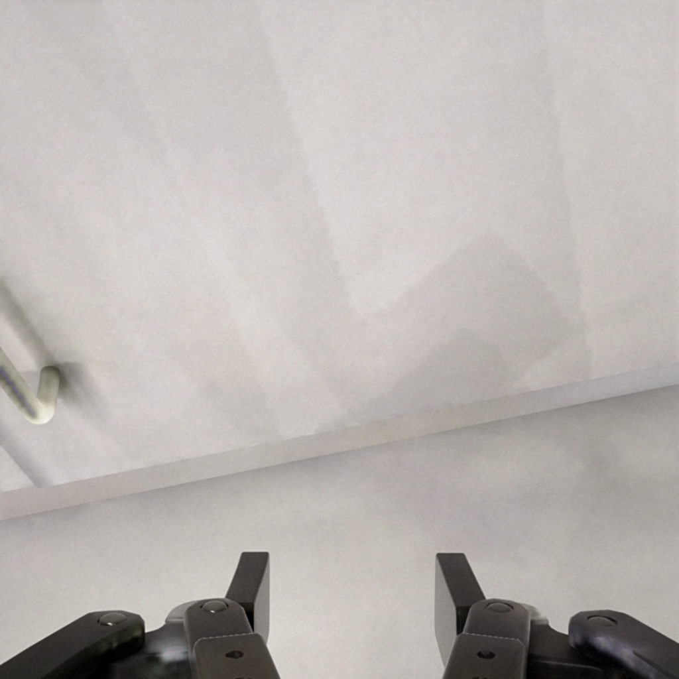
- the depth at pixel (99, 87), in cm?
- 22.6 centimetres
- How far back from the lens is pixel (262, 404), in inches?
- 13.6 inches
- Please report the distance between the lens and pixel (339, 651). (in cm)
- 77.6 centimetres
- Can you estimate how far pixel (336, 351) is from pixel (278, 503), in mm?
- 600 millimetres
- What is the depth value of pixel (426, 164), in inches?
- 10.3 inches
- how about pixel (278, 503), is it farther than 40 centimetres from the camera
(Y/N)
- Y
